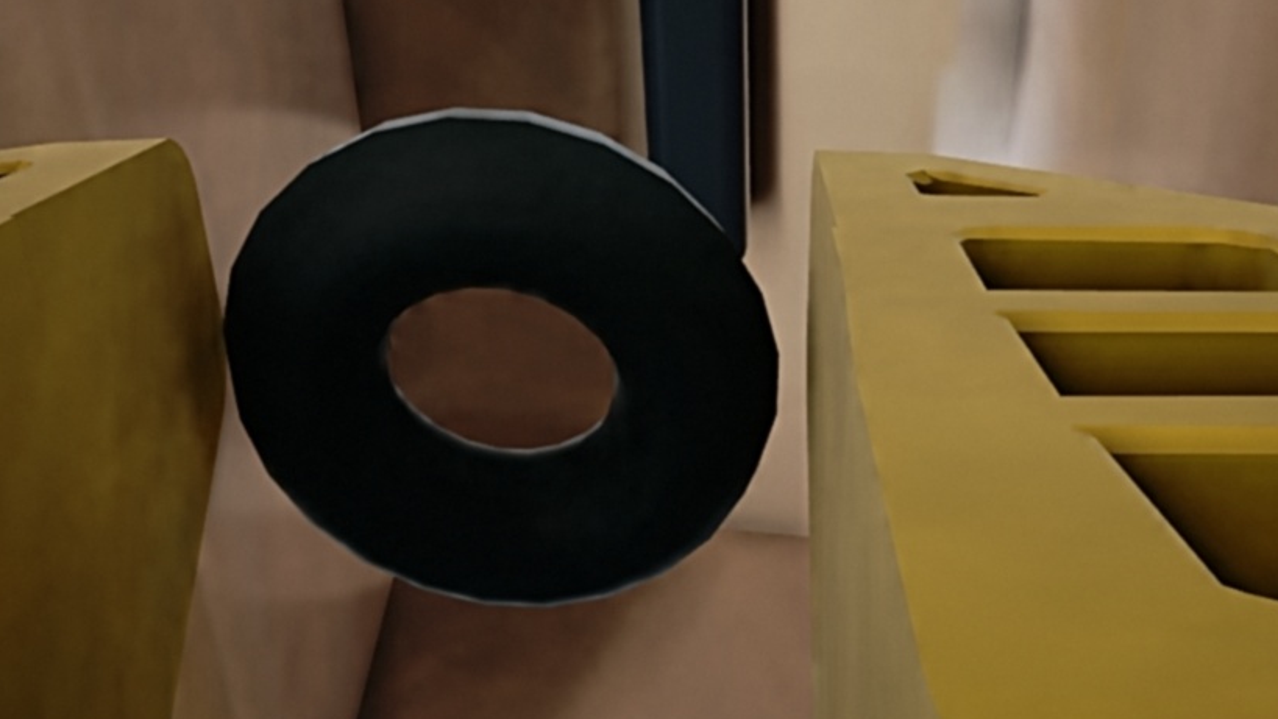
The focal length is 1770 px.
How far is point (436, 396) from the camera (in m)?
0.308
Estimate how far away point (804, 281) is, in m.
0.290
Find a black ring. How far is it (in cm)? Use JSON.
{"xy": [445, 537], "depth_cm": 8.6}
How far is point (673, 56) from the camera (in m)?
0.250
